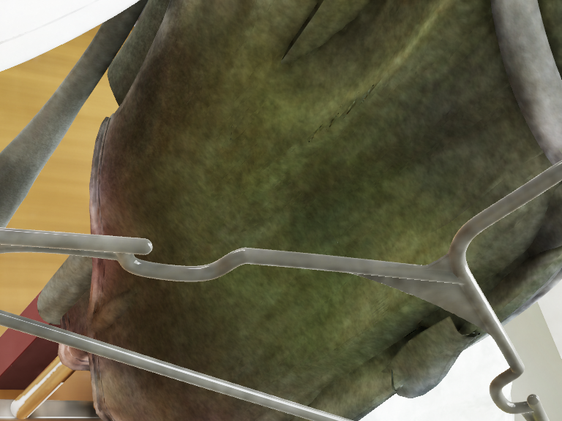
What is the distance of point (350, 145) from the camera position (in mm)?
531

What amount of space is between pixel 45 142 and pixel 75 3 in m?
0.59

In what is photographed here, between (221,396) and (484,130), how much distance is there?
0.937 ft

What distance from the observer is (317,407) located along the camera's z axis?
0.62m

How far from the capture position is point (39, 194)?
142.6 cm

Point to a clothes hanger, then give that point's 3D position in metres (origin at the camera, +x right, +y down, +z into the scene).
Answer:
(459, 289), at (0.075, 0.033, 0.389)

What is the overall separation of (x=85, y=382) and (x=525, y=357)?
0.59 meters

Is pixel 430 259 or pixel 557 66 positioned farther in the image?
pixel 430 259

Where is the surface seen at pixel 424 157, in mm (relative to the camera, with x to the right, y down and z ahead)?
(79, -29, 509)

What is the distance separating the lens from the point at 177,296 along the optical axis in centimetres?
65.0

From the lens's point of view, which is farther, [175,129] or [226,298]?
[226,298]

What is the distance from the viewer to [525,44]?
42.4cm

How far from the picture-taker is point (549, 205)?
47.6 cm

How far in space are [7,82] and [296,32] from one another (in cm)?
108.6

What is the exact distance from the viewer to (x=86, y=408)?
1.13 metres

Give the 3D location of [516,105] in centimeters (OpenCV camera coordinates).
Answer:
(11.7, -5.2, 46.2)

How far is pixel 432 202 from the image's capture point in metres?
0.52

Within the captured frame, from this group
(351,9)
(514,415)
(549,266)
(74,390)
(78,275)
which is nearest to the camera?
(549,266)
